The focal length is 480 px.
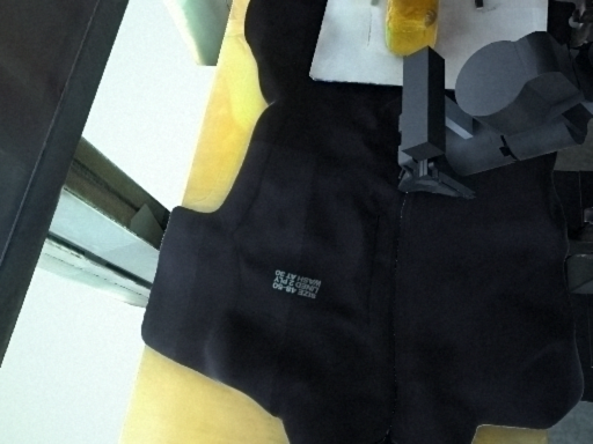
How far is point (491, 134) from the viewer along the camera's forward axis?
0.410m

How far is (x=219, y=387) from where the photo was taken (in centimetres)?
54.8

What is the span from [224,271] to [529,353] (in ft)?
1.119

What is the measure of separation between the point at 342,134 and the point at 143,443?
43.6 cm

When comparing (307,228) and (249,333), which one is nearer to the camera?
(249,333)

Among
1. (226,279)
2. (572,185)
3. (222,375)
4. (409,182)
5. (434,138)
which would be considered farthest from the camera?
(572,185)

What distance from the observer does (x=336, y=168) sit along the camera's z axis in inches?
23.03

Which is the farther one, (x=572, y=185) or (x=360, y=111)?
(x=572, y=185)

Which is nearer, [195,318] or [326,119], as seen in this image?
[195,318]

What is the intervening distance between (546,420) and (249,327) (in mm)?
312

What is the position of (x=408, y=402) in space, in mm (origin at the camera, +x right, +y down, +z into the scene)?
(113, 183, 480)

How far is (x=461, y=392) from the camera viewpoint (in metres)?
0.473

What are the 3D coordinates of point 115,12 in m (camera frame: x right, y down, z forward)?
(-0.201, -0.233, 0.527)

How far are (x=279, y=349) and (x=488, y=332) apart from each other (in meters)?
0.220

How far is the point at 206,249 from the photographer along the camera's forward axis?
1.911 ft

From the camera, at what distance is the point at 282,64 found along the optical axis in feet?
2.113

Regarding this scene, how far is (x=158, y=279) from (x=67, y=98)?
24.0 cm

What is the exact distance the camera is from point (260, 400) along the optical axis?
0.492 meters

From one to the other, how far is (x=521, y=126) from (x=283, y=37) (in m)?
0.404

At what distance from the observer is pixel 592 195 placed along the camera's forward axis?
1147 millimetres

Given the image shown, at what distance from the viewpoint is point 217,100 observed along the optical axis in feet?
2.269

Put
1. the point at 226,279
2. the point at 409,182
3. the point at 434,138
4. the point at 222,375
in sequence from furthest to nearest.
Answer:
the point at 226,279, the point at 409,182, the point at 222,375, the point at 434,138

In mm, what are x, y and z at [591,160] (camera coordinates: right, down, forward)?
(797, -168, 1286)
